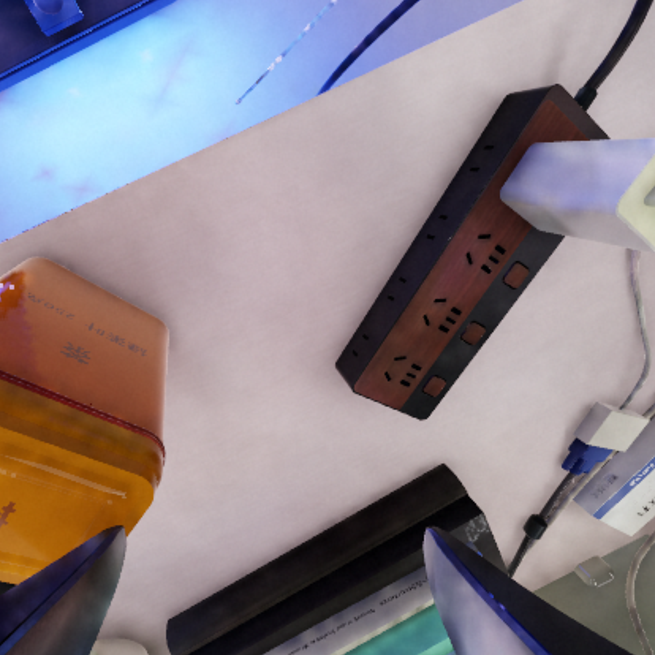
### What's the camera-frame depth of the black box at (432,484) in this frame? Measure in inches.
13.3

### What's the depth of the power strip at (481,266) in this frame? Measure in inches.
10.2

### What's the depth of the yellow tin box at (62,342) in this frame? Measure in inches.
5.4

